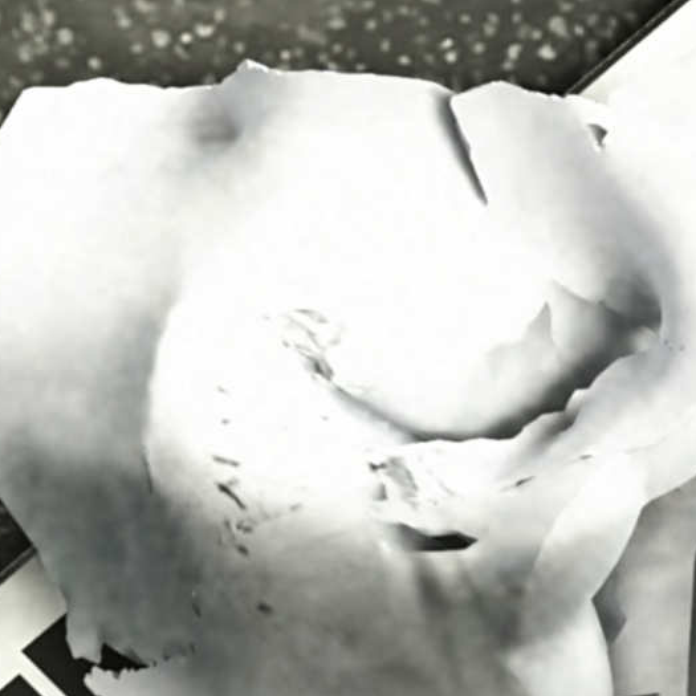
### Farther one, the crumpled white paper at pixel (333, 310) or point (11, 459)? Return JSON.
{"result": "point (11, 459)"}

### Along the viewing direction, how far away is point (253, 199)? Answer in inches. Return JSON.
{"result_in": 6.9}

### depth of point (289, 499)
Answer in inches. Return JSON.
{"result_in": 6.7}

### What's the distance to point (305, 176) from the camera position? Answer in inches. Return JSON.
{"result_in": 6.9}

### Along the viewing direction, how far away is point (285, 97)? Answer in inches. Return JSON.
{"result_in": 7.1}

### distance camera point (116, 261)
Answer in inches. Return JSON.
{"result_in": 7.2}

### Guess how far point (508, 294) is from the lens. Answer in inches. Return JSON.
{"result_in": 7.4}

